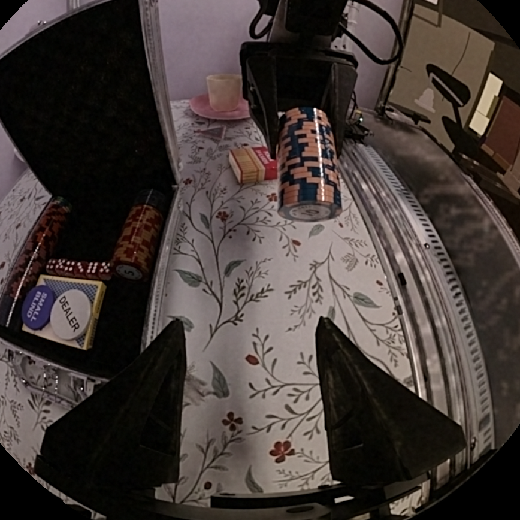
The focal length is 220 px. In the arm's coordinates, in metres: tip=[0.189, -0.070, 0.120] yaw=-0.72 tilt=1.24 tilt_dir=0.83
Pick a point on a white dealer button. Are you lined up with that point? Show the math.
White dealer button: at (75, 304)
Going straight down, the gripper lands at: (245, 360)
Offset right in the picture ≈ -0.148 m
Offset up in the picture ≈ 0.022 m
Picture right, in the arm's axes = (cos(yaw), sin(yaw)) = (cos(-0.72), sin(-0.72)) = (0.752, -0.659)
Picture up, in the arm's axes = (-sin(yaw), cos(yaw)) = (0.659, 0.752)
Move = offset right × picture right + offset up × picture up = -0.148 × (0.752, -0.659) + 0.022 × (0.659, 0.752) = (-0.097, 0.114) m
New position = tip + move = (0.189, -0.070) + (-0.097, 0.114) = (0.092, 0.044) m
Distance to move = √((-0.097)² + 0.114²) = 0.150 m
Lined up (within 0.02 m)? 0.150 ≥ 0.02, so no
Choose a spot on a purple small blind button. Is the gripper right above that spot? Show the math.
Purple small blind button: at (39, 304)
Going straight down, the gripper lands at: (245, 360)
Offset right in the picture ≈ -0.197 m
Offset up in the picture ≈ 0.014 m
Picture right, in the arm's axes = (cos(yaw), sin(yaw)) = (cos(-0.72), sin(-0.72)) = (0.752, -0.659)
Picture up, in the arm's axes = (-sin(yaw), cos(yaw)) = (0.659, 0.752)
Move = offset right × picture right + offset up × picture up = -0.197 × (0.752, -0.659) + 0.014 × (0.659, 0.752) = (-0.139, 0.140) m
New position = tip + move = (0.189, -0.070) + (-0.139, 0.140) = (0.050, 0.070) m
Distance to move = √((-0.139)² + 0.140²) = 0.197 m
Lined up (within 0.02 m)? 0.197 ≥ 0.02, so no
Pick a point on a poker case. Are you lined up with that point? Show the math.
Poker case: at (100, 111)
Going straight down, the gripper lands at: (245, 360)
Offset right in the picture ≈ -0.152 m
Offset up in the picture ≈ 0.173 m
Picture right, in the arm's axes = (cos(yaw), sin(yaw)) = (cos(-0.72), sin(-0.72)) = (0.752, -0.659)
Picture up, in the arm's axes = (-sin(yaw), cos(yaw)) = (0.659, 0.752)
Move = offset right × picture right + offset up × picture up = -0.152 × (0.752, -0.659) + 0.173 × (0.659, 0.752) = (0.000, 0.230) m
New position = tip + move = (0.189, -0.070) + (0.000, 0.230) = (0.189, 0.160) m
Distance to move = √(0.000² + 0.230²) = 0.230 m
Lined up (within 0.02 m)? 0.230 ≥ 0.02, so no
